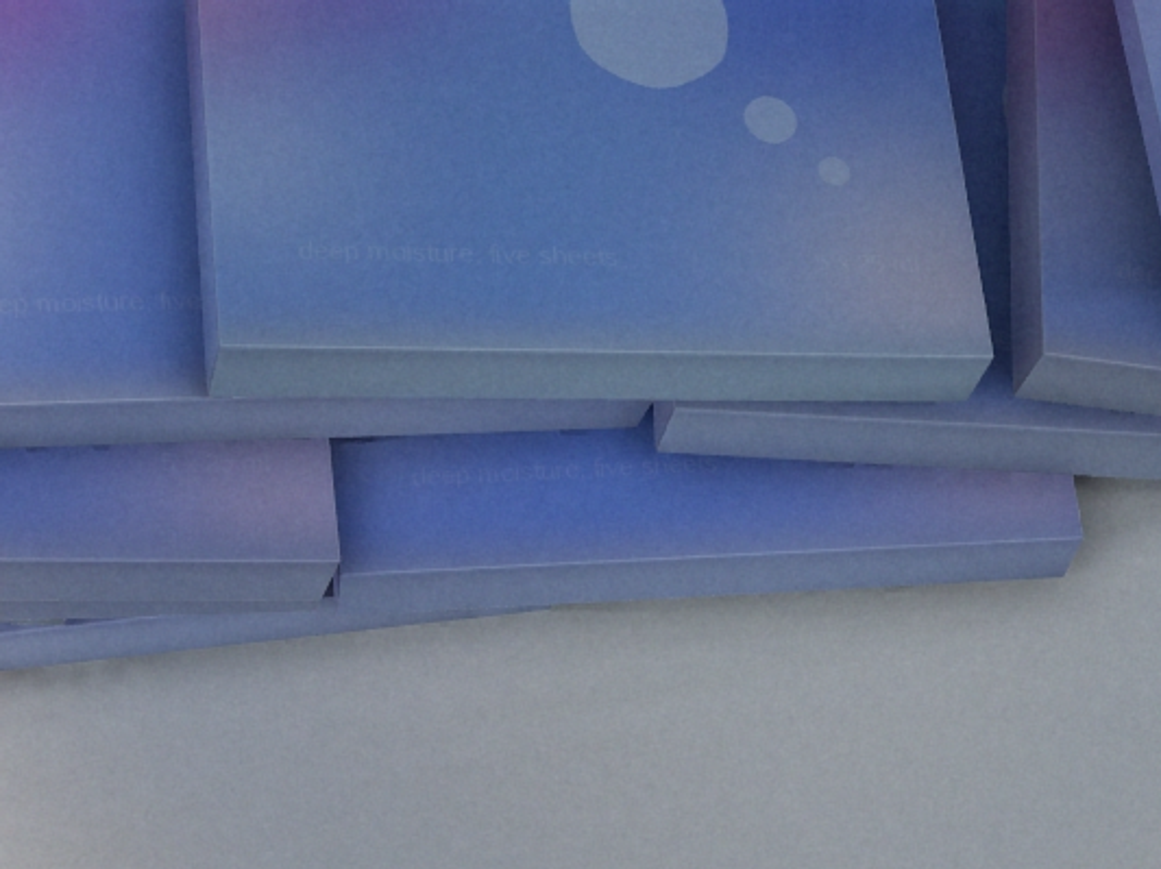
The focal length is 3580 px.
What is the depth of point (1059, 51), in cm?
69.0
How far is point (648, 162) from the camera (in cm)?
66.2
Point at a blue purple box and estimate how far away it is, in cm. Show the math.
Location: (103, 521)
Endpoints: (169, 442), (169, 600)
Span in pixels = 600 − 442 = 158 px
True span ≈ 2.9 cm
Depth = focal length × true span / span in pixels = 3580 × 2.9 / 158 = 65.7 cm
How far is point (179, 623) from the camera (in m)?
0.70
